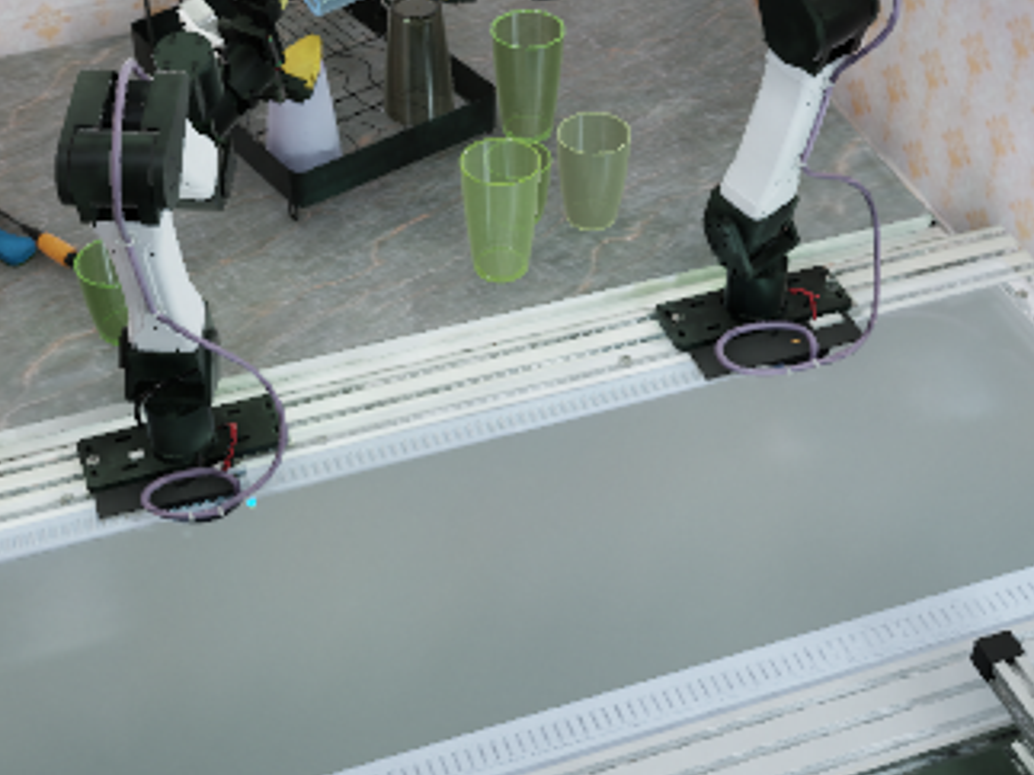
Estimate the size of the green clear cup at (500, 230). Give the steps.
True size: about 15.1 cm
Opposite edges: (500, 138), (500, 281)
Size in pixels = 281 - 138 = 143 px
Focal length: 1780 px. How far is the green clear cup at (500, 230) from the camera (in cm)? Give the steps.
Depth = focal length * true size / size in pixels = 1780 * 15.1 / 143 = 188.0 cm
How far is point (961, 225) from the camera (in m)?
2.045
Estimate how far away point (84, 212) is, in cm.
145.5
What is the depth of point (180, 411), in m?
1.666
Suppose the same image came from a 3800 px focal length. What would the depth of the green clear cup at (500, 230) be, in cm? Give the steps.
Depth = focal length * true size / size in pixels = 3800 * 15.1 / 143 = 401.3 cm
